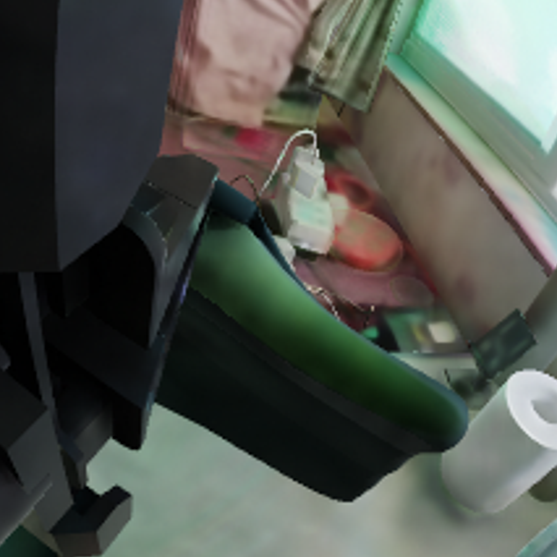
the folded dark green cloth at pixel (281, 377) camera depth: 198 millimeters
the power strip at pixel (296, 210) or the point at (385, 43) farther away: the point at (385, 43)
the power strip at pixel (296, 210) → the folded dark green cloth at pixel (281, 377) length: 686 millimeters
estimated depth of the point at (87, 294): 98 millimeters
nearer item, the point at (291, 315) vs the point at (218, 440): the point at (291, 315)
the point at (385, 498) → the point at (142, 542) length: 239 millimeters
the point at (265, 71) vs the white paper roll at pixel (498, 464) nearer: the white paper roll at pixel (498, 464)
